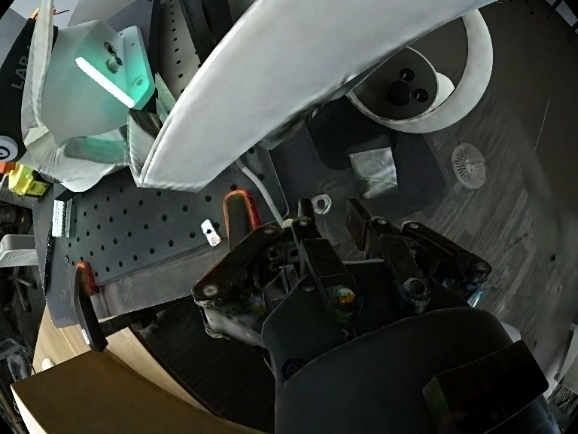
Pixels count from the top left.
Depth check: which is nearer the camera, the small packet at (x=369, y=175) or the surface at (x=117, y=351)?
The small packet at (x=369, y=175)
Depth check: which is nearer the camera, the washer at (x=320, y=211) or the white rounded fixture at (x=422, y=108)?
The white rounded fixture
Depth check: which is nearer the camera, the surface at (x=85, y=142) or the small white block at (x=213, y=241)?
The surface at (x=85, y=142)
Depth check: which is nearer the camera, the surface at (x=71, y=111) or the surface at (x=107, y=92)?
The surface at (x=71, y=111)
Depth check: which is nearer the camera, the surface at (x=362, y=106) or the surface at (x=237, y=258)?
The surface at (x=237, y=258)
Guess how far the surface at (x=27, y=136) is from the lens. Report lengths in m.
0.065 meters
